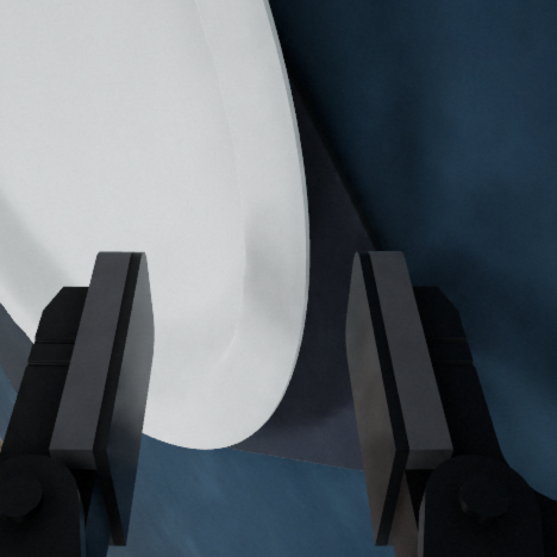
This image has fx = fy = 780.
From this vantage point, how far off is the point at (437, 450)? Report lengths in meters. The camera is 0.091 m from the point at (437, 450).
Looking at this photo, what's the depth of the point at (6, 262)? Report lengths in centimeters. 24.6 cm or so.
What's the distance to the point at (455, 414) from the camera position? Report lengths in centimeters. The point at (455, 414) sits about 9.9 cm away.
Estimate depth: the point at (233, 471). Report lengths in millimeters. 229 mm from the camera.
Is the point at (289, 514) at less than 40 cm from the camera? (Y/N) Y.
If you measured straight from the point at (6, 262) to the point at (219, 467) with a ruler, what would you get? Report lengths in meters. My estimate is 0.094 m.
